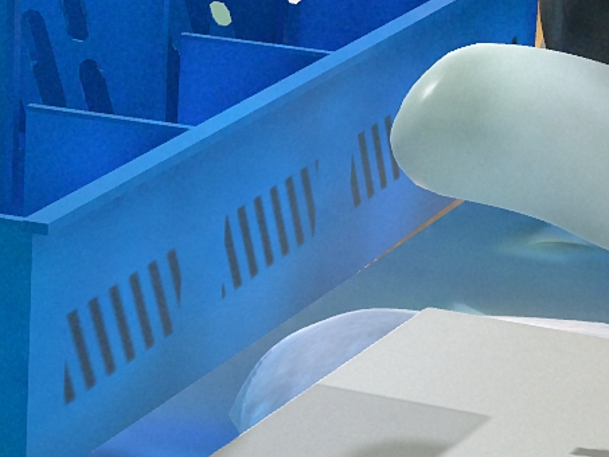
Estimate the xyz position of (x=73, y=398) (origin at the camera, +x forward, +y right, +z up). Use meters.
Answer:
(0.592, -0.043, -0.032)

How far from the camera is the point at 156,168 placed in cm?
60.7

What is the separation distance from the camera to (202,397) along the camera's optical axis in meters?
0.61

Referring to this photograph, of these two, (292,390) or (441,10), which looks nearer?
(292,390)

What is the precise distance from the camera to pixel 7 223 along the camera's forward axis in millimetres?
564

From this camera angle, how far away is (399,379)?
459 millimetres

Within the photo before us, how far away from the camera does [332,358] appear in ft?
1.88

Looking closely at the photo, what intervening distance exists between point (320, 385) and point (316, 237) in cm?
25.8

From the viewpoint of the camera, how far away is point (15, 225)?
0.56 meters

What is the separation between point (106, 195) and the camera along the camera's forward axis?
0.58 metres

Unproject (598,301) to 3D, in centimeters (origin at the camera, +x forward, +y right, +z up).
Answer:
(68.4, 6.4, -1.6)

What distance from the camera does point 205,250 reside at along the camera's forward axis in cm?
64.6

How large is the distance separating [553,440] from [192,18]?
0.38m

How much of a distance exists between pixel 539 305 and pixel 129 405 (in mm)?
106

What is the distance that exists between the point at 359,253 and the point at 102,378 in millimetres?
151

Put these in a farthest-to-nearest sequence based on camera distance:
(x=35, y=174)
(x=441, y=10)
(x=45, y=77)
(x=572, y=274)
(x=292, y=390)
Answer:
(x=45, y=77), (x=441, y=10), (x=572, y=274), (x=35, y=174), (x=292, y=390)

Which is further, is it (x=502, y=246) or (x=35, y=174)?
(x=502, y=246)

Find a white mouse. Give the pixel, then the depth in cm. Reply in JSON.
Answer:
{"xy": [541, 153], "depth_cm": 67.8}
